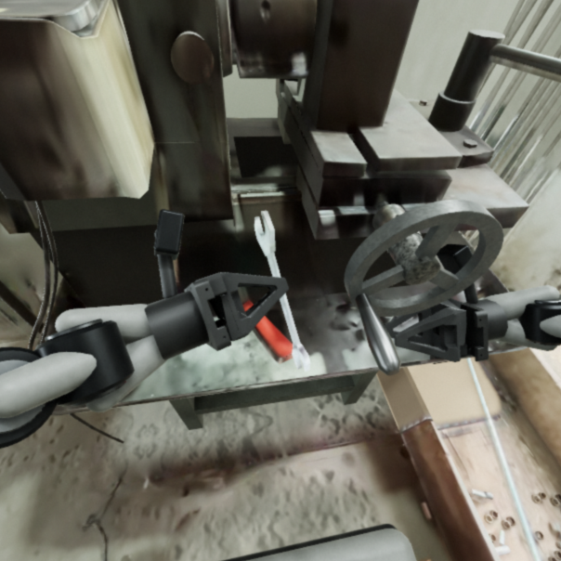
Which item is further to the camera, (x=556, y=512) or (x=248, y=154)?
(x=556, y=512)

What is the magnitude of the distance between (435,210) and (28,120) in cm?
27.0

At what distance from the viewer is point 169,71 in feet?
0.817

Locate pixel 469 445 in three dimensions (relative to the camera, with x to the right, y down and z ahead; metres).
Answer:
(0.596, 0.520, 0.950)

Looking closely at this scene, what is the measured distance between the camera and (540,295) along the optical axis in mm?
381

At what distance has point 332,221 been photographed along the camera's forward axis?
323 millimetres

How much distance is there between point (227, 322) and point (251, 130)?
1.216 ft

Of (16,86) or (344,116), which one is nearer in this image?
(16,86)

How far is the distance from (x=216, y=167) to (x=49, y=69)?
6.42 inches

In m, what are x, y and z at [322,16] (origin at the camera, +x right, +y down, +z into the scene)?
(0.039, -0.241, 0.279)

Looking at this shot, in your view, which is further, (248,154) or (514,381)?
(514,381)

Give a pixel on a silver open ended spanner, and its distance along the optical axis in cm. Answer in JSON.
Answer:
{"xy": [269, 239], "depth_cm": 33.1}

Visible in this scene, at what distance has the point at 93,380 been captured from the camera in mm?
223

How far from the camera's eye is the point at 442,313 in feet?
1.245

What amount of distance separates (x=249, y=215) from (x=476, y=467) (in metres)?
1.045

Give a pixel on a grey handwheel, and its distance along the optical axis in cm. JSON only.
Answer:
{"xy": [410, 249], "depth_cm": 27.4}

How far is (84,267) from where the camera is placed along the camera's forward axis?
40.7 centimetres

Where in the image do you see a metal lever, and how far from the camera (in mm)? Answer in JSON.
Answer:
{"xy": [469, 67], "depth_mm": 371}

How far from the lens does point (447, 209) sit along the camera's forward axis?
223 mm

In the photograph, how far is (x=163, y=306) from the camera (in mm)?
282
